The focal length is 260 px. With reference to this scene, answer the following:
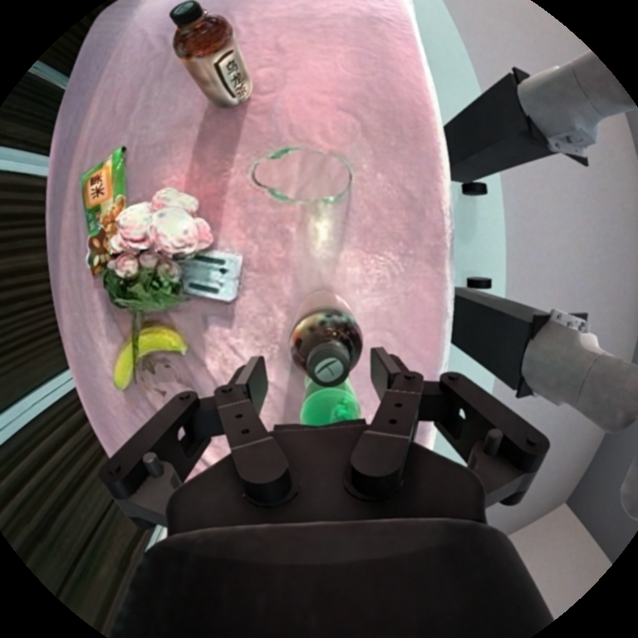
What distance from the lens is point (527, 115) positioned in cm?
27.0

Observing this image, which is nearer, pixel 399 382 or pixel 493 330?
pixel 399 382

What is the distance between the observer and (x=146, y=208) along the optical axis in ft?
0.820

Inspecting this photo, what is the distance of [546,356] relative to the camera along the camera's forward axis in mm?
337

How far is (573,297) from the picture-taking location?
111.4cm

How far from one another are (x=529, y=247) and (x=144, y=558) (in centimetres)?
157.4

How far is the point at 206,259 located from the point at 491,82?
1697 mm

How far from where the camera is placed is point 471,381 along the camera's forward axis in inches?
3.68

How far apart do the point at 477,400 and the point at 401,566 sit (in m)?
0.080

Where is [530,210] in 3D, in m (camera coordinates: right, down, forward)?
(1.109, -0.569, 0.988)

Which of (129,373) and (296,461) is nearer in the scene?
(296,461)

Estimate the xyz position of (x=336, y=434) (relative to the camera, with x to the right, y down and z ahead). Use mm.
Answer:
(5, 35, 76)

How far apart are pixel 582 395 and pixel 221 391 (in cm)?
47.3

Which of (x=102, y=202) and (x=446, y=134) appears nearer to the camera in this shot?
(x=102, y=202)

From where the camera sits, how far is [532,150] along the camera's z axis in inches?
13.81

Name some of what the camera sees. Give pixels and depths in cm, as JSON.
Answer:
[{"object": "flower bouquet", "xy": [134, 231], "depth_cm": 23.5}, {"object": "tea bottle", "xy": [228, 89], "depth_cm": 22.8}, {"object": "brown bottle", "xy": [326, 320], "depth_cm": 20.0}, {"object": "yellow banana", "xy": [161, 339], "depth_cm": 32.9}]

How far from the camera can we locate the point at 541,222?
1.002 metres

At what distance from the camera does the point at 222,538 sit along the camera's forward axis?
21mm
